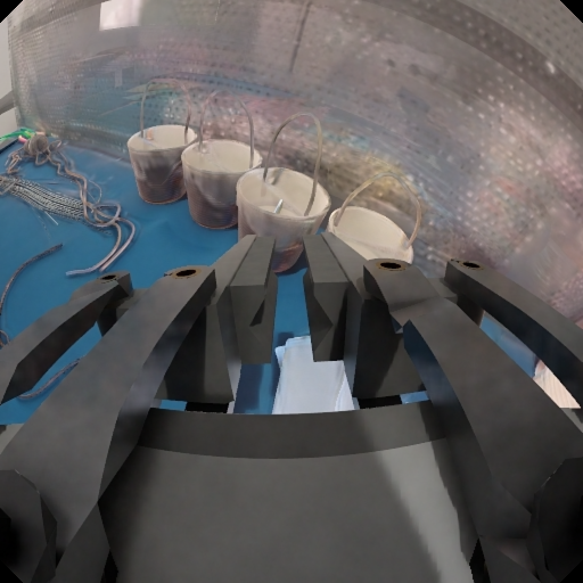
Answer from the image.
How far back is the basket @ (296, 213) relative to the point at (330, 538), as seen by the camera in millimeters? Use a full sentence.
The depth offset of the basket @ (296, 213) relative to the point at (330, 538) is 234 mm.
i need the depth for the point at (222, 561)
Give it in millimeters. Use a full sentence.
The picture puts the point at (222, 561) at a depth of 11 mm.
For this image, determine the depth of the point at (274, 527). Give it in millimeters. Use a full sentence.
Seen from the camera, the point at (274, 527) lies at a depth of 13 mm.
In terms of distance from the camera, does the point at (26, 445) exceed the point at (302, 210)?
no
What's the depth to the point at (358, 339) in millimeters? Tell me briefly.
The camera depth at the point at (358, 339) is 50 mm.
